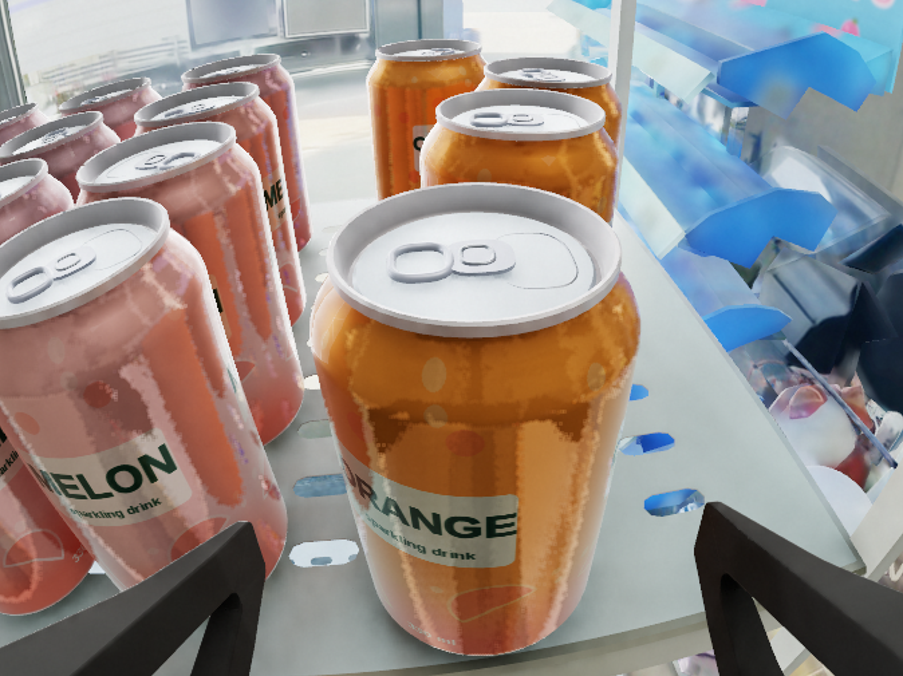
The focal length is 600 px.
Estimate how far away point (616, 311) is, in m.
0.102
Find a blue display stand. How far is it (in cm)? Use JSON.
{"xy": [737, 7], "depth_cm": 54.0}
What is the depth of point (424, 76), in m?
0.259
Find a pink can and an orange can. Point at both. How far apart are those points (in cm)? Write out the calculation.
Pink can: at (149, 396), depth ≈ 10.9 cm
Orange can: at (461, 379), depth ≈ 9.0 cm
Difference across the image ≈ 6.6 cm
Depth difference = 10.9 − 9.0 = 1.9 cm
Straight-line distance = √(difference across the image² + depth difference²) = √(6.6² + 1.9²) = 6.9 cm
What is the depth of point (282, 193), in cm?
23.7
